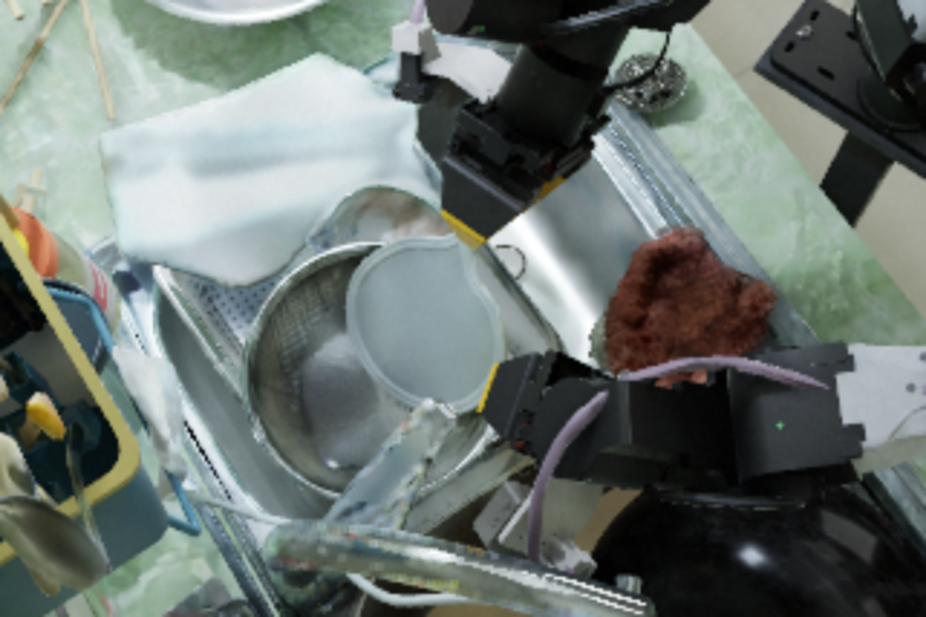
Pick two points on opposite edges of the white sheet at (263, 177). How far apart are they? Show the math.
Actual size: about 23.8 cm
Endpoints: (115, 233), (418, 121)
Size in pixels = sqrt((418 - 115)^2 + (233 - 121)^2) = 323 px
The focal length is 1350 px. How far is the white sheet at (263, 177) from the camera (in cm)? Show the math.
Distance = focal length * actual size / size in pixels = 1350 * 23.8 / 323 = 99.5 cm
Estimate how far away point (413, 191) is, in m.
1.024
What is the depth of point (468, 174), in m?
0.836
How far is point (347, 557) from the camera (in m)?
0.724
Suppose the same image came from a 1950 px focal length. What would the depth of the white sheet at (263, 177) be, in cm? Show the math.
Distance = focal length * actual size / size in pixels = 1950 * 23.8 / 323 = 143.7 cm
